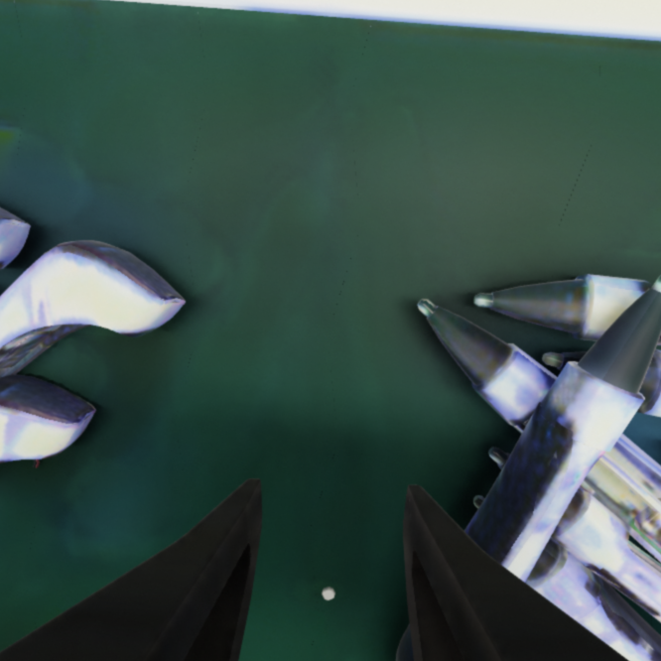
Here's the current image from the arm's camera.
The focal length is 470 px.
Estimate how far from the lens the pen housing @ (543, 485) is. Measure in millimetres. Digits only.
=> 135
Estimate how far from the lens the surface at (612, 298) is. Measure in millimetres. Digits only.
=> 142
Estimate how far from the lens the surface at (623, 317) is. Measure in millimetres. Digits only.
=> 131
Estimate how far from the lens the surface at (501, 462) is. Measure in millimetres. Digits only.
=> 161
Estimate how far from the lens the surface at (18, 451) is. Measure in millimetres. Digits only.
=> 166
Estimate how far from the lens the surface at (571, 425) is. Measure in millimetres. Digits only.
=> 132
